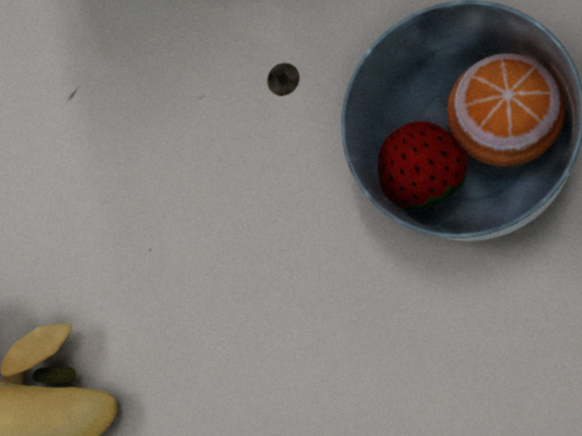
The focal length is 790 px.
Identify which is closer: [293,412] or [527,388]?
[527,388]

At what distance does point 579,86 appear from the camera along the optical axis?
1.141ft

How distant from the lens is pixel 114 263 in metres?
0.480

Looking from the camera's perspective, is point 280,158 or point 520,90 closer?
point 520,90

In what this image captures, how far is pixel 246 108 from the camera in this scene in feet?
1.521

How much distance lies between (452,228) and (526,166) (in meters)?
0.050

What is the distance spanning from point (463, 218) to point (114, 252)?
0.209 m

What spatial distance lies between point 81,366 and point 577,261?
0.289 metres

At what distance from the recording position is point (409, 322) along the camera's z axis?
41.6cm

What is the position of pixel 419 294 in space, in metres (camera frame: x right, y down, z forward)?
(0.068, 0.041, 0.416)

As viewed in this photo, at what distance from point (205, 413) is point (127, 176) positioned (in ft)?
0.487

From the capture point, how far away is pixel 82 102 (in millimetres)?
502

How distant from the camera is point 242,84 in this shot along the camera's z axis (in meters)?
0.467

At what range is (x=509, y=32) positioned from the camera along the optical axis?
385 mm

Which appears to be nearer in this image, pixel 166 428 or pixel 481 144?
pixel 481 144

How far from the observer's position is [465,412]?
15.78 inches

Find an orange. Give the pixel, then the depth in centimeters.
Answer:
(491, 99), 37.3 centimeters

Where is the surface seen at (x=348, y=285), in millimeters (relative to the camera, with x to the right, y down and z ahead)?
(31, 37, 430)
